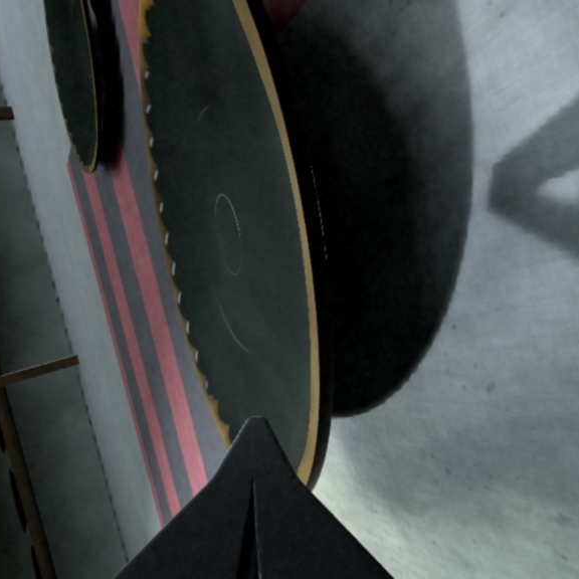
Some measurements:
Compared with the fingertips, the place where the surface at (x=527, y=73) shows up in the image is higher.
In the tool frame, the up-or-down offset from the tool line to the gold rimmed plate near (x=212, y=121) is 6.4 centimetres up.
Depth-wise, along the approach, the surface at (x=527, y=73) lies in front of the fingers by 6.7 centimetres.
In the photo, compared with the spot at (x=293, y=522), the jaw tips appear higher.
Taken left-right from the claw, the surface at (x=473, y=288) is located 8.4 centimetres to the right.
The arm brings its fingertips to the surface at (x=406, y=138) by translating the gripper 6.2 centimetres to the right, 6.2 centimetres up and 10.7 centimetres forward.
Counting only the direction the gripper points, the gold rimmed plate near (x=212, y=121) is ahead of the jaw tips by 17.6 centimetres.
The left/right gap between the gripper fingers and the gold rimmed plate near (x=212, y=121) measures 2.5 centimetres to the left.
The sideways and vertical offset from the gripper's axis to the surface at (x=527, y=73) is 8.5 centimetres to the right and 8.5 centimetres up.
